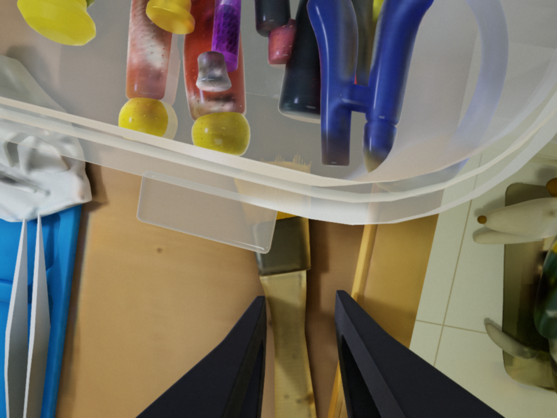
Seen from the camera, of the surface at x=127, y=264 and the surface at x=55, y=25 the further one is the surface at x=127, y=264.
A straight line from the metal tweezers at x=18, y=393 to the surface at x=400, y=87 would be 7 in long.
Going straight from the surface at x=251, y=365 to the surface at x=116, y=216 covers 3 in.
For the metal tweezers at x=18, y=393 versus the surface at x=400, y=87, closer to the camera is the surface at x=400, y=87.
Of the surface at x=116, y=216 and the surface at x=251, y=365, the one with the larger depth is the surface at x=116, y=216.
The surface at x=228, y=82 lies at roughly 4 in from the camera.
